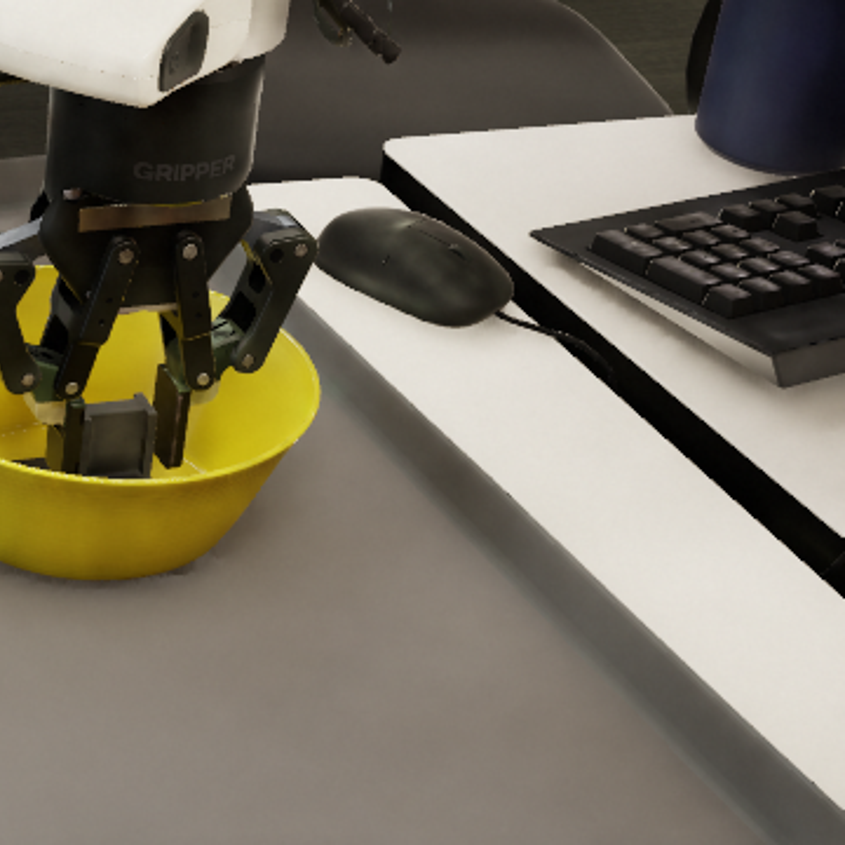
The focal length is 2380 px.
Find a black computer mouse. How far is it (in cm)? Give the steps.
Location: (393, 249)
Endpoints: (329, 221), (502, 308)
Size in the image = √((502 − 329)² + (308 − 221)²) = 194 px
Physical size ≈ 10.0 cm
Distance = focal length × physical size / size in the image = 2380 × 10.0 / 194 = 122.7 cm
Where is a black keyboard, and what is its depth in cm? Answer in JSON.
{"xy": [785, 252], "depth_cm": 116.0}
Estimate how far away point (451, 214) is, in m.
1.246
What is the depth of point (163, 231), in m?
0.875
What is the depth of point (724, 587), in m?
0.964
